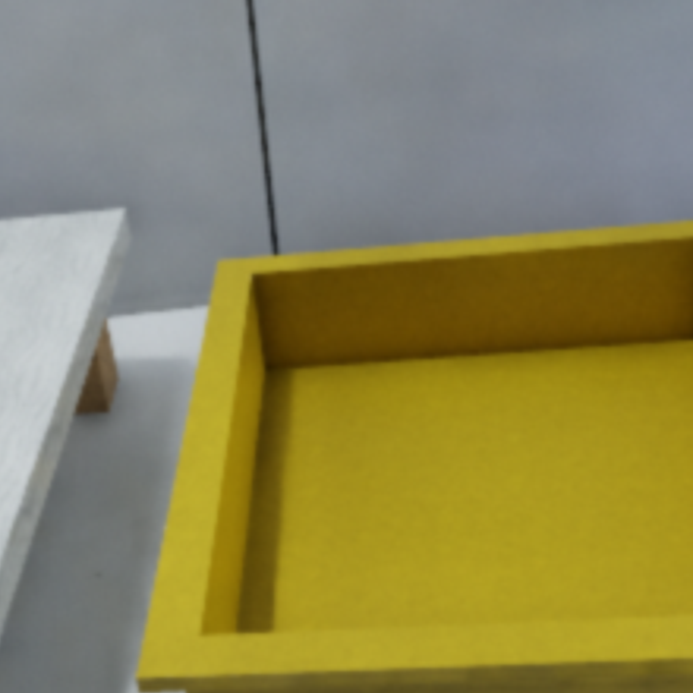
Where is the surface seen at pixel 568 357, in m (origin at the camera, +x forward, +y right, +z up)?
(0.752, 0.129, -0.008)

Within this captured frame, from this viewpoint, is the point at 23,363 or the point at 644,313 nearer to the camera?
the point at 23,363

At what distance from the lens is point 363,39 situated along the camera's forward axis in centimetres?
79.0

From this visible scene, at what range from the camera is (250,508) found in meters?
0.644

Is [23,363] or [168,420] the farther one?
[168,420]

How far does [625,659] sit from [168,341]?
1.483 ft

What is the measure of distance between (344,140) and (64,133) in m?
0.180

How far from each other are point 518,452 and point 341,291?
14.7 cm

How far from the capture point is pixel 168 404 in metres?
0.750

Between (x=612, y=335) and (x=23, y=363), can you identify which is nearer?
(x=23, y=363)

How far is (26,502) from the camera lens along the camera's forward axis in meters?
0.497

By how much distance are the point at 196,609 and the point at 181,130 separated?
0.410 m

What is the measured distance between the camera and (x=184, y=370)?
2.578 feet

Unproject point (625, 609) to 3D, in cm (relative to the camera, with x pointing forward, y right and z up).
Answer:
(55.8, 12.3, -11.7)

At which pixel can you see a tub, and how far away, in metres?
(511,555), 0.596 metres

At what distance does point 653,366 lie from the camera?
73.5 cm

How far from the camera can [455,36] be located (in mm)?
794

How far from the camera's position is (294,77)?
0.798m
